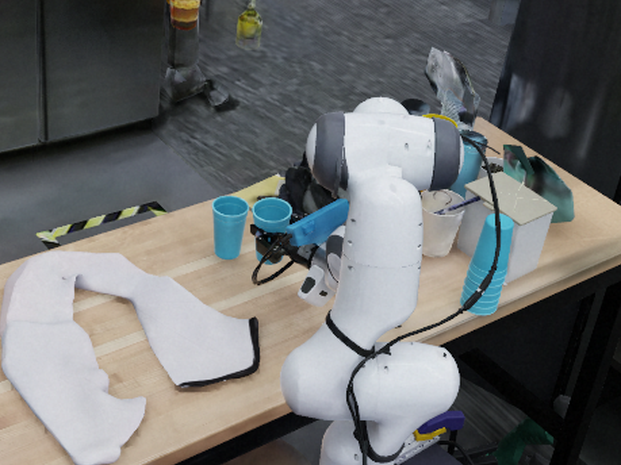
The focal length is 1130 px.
**Question:** Determine the distance from the white cloth @ (42,365) to the light blue cup @ (272,210). Use meters. Leave out the unit.
**Answer:** 0.53

**Question:** Tell me the distance from the viewpoint to the point at (425,318). Use meters. Leave out the unit.
**Answer:** 2.22

**Question:** From the point at (578,75), how far is the point at (425,318) (meters)? Leave out the unit.
**Answer:** 1.01

